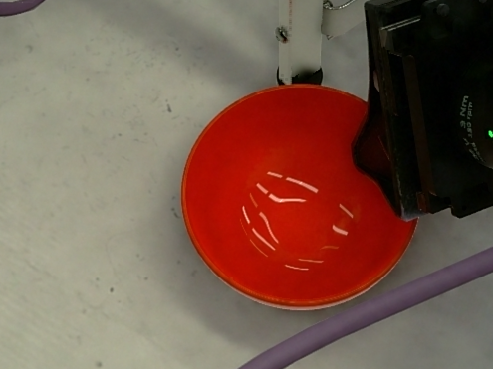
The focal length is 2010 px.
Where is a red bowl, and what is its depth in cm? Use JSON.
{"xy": [306, 254], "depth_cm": 99.2}
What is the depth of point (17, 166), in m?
1.032
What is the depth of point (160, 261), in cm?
100.8
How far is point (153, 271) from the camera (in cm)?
100.7
